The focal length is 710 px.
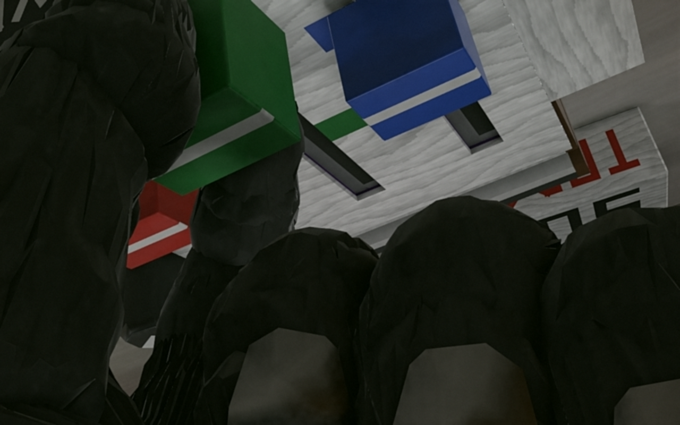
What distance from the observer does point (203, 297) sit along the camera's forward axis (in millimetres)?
120

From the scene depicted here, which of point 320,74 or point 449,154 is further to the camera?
point 449,154

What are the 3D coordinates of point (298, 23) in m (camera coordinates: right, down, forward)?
(-0.009, -0.039, 0.147)

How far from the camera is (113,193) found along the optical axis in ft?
0.210

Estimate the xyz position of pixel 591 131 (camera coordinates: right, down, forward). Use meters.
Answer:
(0.129, -0.042, 0.364)

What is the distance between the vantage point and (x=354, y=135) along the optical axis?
188mm

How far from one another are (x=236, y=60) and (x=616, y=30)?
108 millimetres

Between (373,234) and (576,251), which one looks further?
(373,234)

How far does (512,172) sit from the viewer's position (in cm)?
22.8

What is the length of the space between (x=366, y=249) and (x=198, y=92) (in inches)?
1.13

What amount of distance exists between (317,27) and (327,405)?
0.363ft

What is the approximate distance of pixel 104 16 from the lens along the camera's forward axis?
0.076 m

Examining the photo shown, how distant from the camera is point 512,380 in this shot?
0.152ft

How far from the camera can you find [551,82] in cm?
18.2

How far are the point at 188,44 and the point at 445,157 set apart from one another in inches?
5.14

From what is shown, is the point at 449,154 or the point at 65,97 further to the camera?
the point at 449,154

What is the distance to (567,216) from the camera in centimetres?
36.7

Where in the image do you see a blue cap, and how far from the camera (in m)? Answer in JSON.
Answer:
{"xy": [431, 62], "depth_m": 0.128}
